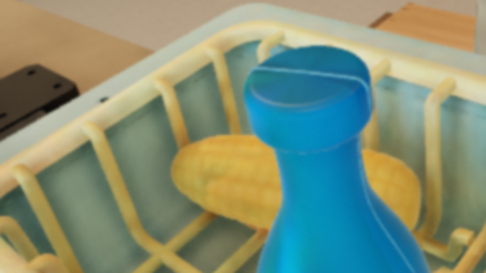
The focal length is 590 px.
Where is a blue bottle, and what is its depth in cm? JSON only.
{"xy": [334, 244], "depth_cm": 8.5}
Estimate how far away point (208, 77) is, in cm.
23.7
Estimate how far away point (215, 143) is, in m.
0.21
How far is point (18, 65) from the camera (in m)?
0.51
